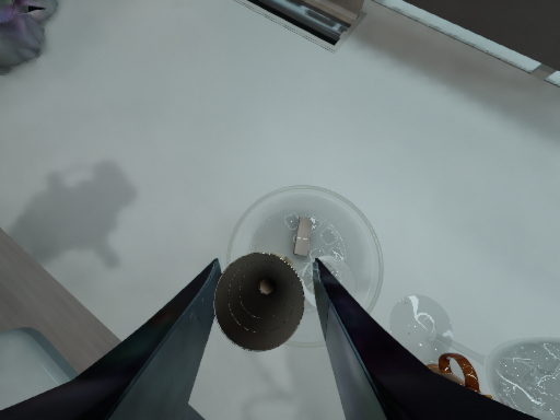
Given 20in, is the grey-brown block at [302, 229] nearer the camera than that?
yes
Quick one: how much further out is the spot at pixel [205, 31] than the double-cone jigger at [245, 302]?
approx. 9.5in
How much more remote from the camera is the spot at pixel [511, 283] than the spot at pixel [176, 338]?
approx. 7.4in
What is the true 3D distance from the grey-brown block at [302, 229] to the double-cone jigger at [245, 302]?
approx. 6.0in
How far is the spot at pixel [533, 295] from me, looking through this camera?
approx. 9.8in
